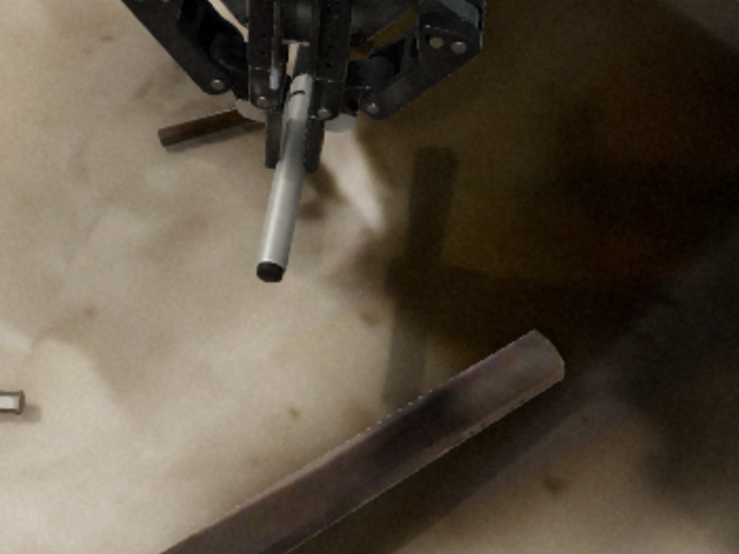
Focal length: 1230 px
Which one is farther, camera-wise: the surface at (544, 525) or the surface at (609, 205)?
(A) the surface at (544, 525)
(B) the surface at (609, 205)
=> (B) the surface at (609, 205)
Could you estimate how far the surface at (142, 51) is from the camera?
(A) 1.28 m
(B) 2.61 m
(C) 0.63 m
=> (C) 0.63 m
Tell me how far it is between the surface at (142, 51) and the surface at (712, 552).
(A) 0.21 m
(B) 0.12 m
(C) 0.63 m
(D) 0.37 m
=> (D) 0.37 m
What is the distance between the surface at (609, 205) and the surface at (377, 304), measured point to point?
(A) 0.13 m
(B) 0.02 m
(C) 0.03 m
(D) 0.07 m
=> (A) 0.13 m
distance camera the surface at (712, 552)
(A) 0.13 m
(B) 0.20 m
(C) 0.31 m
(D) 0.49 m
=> (D) 0.49 m
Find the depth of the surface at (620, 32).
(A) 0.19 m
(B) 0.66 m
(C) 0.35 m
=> (B) 0.66 m
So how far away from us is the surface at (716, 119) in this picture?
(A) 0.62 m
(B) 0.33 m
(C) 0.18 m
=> (A) 0.62 m
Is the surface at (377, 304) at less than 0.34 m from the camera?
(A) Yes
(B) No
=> (B) No
